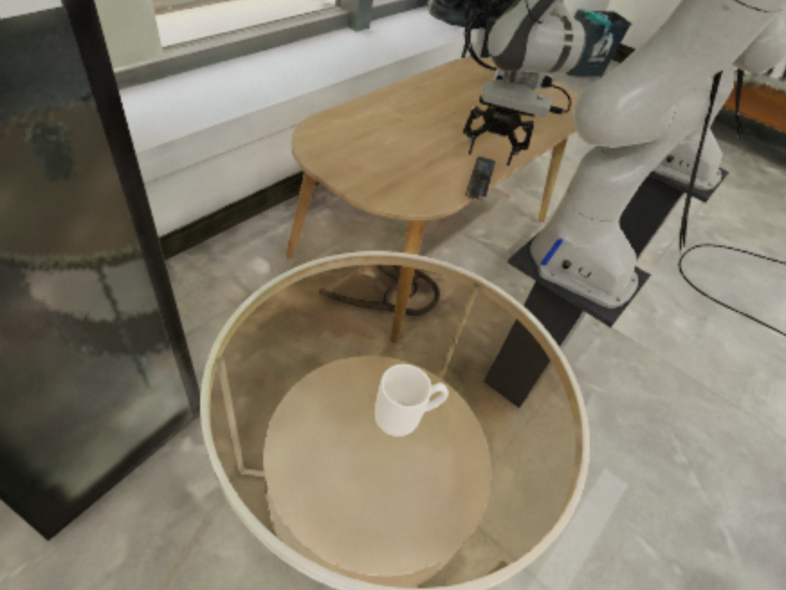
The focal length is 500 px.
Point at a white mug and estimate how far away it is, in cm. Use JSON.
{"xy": [395, 406], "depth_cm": 67.5}
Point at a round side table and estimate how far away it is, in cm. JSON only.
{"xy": [449, 471], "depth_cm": 71.6}
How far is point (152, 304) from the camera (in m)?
0.86
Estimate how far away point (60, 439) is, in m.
0.86
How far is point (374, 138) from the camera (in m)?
1.30
